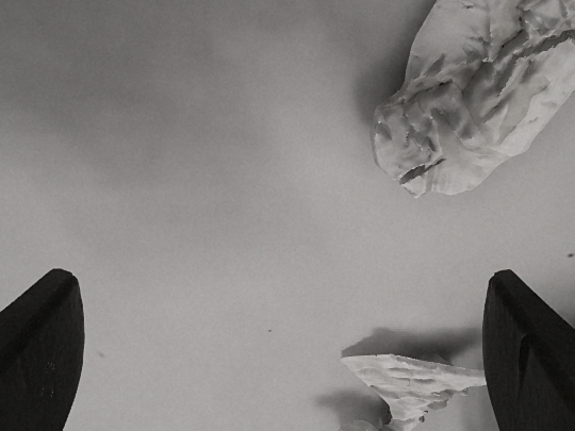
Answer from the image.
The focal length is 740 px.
Give the depth of the white crumpled tissue at column 474, row 63 relative to the camera. Measure in millimetres.
Answer: It's about 197 millimetres away.
Please compute the straight-line distance between the spot at column 569, row 79 and the white crumpled tissue at column 474, row 63. Measure in millimetres.
Answer: 27 millimetres or so.
What is the depth value of the spot at column 42, row 255? Measure in millimetres.
Answer: Maybe 275 millimetres.
